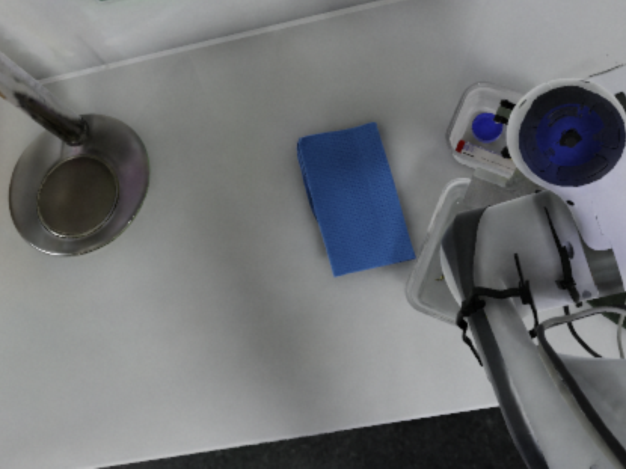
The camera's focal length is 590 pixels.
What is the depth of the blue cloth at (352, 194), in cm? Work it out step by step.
True span: about 19.4 cm
Endpoints: (334, 131), (373, 268)
Span in pixels = sqrt((373 - 334)^2 + (268 - 131)^2) = 142 px
Depth = focal length * true span / span in pixels = 590 * 19.4 / 142 = 80.6 cm
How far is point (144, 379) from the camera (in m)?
0.77
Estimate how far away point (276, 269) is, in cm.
78.6
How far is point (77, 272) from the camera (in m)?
0.83
